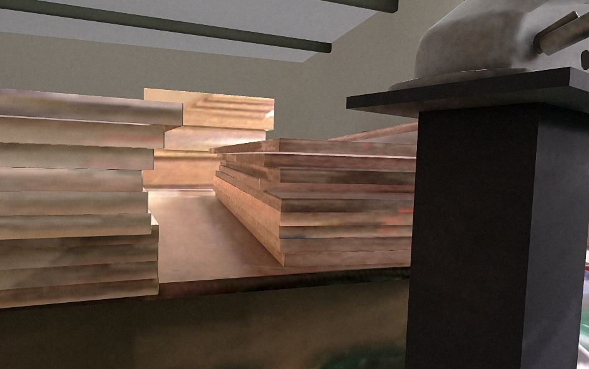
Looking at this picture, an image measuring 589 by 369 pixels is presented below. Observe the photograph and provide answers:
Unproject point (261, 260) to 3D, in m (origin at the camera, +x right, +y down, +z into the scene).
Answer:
(-0.045, 0.104, 0.598)

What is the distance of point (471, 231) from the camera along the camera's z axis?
395 millimetres

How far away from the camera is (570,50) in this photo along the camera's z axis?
37.7 cm

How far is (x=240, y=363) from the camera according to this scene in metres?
0.64

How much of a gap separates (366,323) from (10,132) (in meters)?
0.56

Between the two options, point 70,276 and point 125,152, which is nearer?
point 125,152

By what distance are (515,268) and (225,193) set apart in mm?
890

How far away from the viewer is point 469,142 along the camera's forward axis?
0.40 metres

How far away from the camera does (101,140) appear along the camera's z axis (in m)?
0.34

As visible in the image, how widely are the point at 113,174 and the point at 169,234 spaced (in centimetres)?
43.1

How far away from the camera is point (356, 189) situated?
68.7cm

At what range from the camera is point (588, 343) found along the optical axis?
7.202ft

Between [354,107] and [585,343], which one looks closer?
[354,107]

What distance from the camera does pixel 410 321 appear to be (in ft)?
1.48

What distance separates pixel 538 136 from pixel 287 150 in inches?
12.01

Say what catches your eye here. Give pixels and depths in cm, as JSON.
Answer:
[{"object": "brown board", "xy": [295, 243], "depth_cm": 57.0}]

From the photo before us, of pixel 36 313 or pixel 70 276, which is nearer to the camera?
pixel 70 276

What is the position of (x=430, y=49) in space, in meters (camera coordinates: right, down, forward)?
(0.123, -0.122, 0.397)
